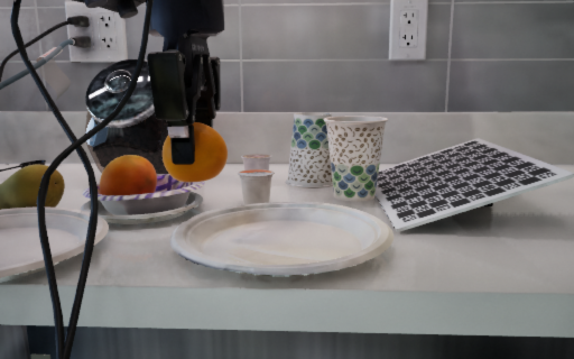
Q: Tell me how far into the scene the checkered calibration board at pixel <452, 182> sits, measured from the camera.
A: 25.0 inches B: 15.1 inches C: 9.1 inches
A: A
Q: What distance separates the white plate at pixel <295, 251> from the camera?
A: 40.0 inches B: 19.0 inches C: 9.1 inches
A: B
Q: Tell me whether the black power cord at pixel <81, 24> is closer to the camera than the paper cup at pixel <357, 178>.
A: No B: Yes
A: A
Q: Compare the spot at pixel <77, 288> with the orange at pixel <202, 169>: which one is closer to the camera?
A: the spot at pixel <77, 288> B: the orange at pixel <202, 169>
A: A
